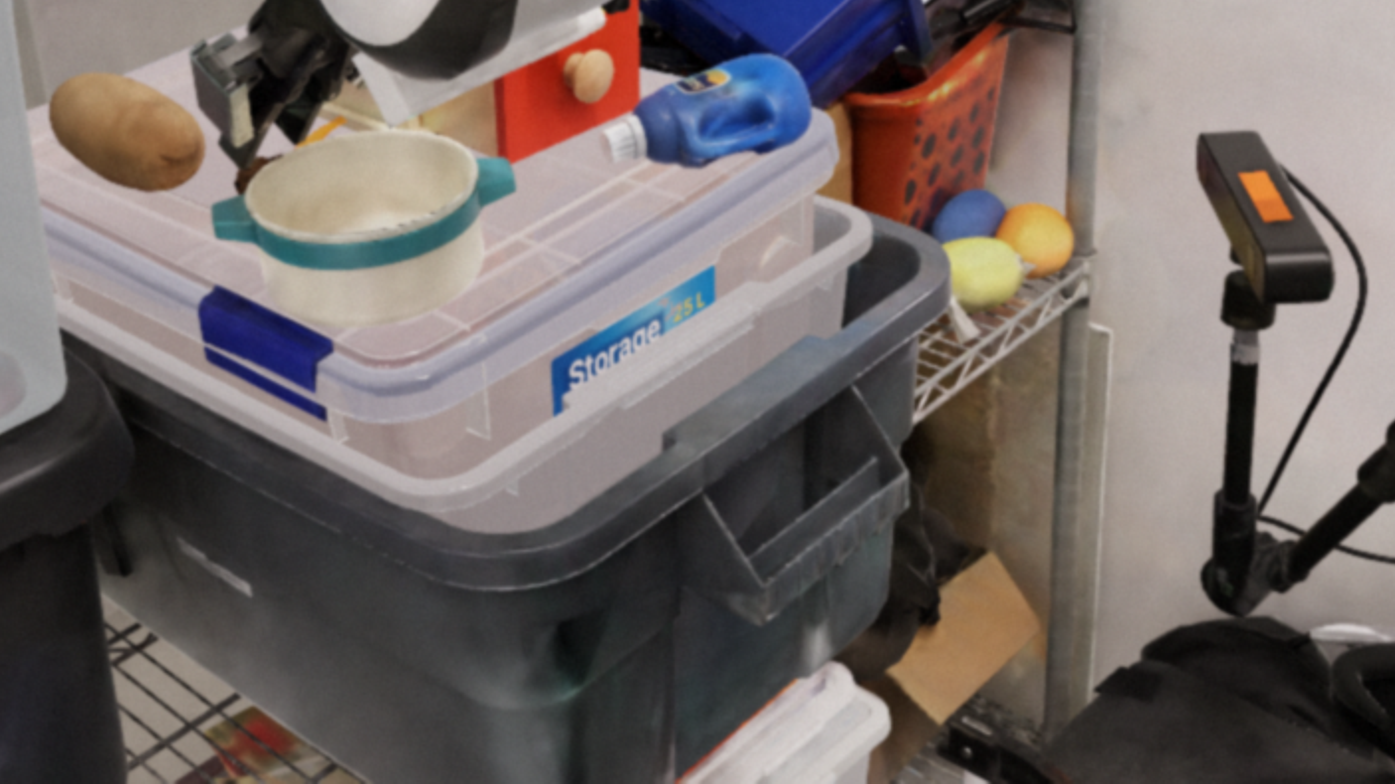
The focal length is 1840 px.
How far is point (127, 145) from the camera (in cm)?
109.3
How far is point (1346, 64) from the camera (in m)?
1.48
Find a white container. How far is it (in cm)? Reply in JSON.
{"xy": [358, 195], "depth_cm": 104.1}
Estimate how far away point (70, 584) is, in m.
1.03
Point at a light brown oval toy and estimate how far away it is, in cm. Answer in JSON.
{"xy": [135, 145], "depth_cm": 108.9}
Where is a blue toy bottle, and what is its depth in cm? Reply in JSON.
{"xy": [693, 112], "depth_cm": 106.9}
